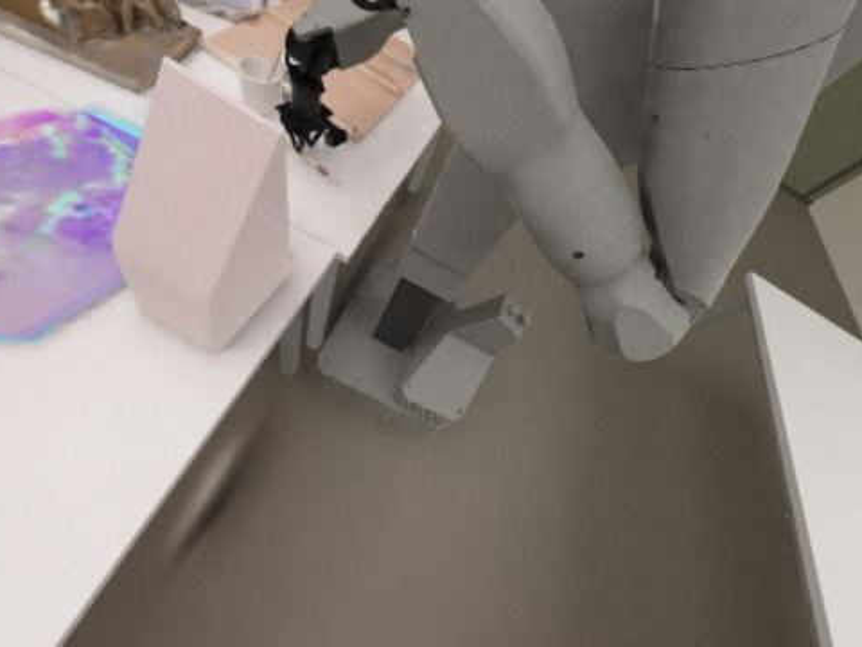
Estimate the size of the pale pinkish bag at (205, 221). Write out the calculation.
Physical size ≈ 36.8 cm
Opposite edges: (188, 341), (224, 91)
Size in the image = sqrt((224 - 188)^2 + (341 - 91)^2) = 253 px
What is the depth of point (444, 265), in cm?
77.2
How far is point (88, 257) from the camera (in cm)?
56.5
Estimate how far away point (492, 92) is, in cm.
26.6
